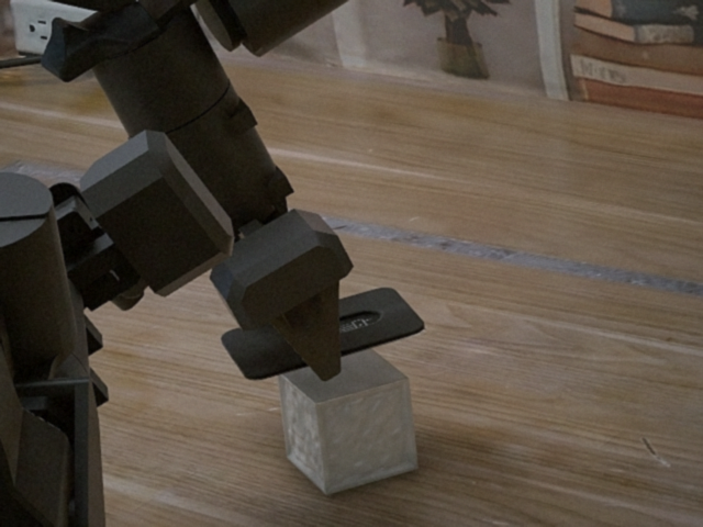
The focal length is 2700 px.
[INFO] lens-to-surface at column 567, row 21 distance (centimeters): 193
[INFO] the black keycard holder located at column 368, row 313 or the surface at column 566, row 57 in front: black keycard holder located at column 368, row 313
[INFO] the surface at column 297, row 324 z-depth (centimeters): 134
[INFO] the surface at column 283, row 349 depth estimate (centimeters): 138
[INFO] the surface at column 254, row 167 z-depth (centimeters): 133
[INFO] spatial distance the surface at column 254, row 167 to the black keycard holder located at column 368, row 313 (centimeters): 12
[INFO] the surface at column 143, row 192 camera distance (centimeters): 109
